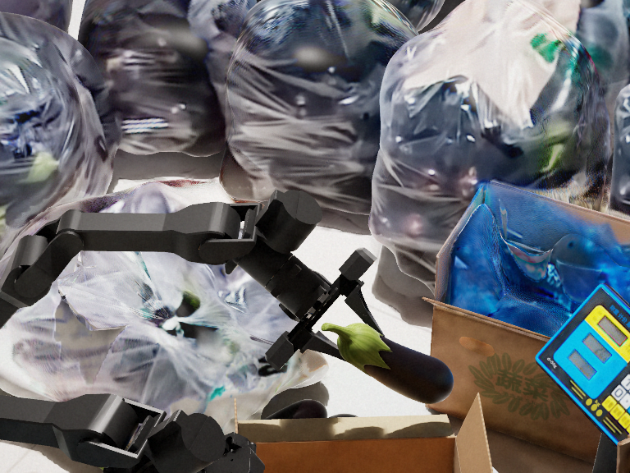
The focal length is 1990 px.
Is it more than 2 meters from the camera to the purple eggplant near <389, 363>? yes
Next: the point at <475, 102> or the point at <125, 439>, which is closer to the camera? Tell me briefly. The point at <125, 439> is closer to the camera.
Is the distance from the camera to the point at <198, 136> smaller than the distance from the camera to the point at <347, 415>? no
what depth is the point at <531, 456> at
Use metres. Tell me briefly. I'd say 2.99 meters.
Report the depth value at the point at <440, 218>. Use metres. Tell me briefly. I'd estimate 3.07 meters.
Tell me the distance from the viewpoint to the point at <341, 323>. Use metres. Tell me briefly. Close to 3.20 meters.
